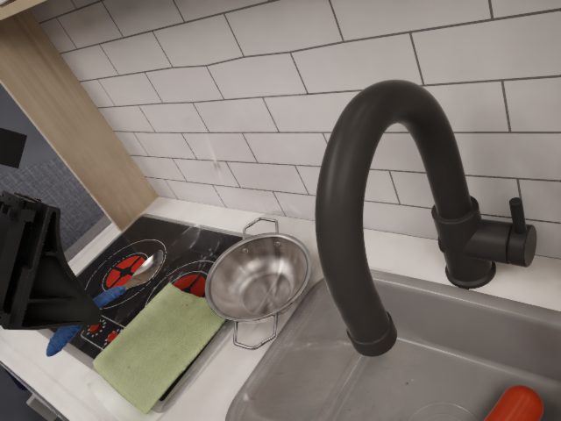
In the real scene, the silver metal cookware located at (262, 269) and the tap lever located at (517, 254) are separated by 22.8 centimeters, point to point.
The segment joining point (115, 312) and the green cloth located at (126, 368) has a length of 9.5 centimeters.
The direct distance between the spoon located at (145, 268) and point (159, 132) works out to 16.8 centimeters.
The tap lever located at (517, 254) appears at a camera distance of 31.9 centimeters.
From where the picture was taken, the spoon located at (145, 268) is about 49.2 centimeters away.
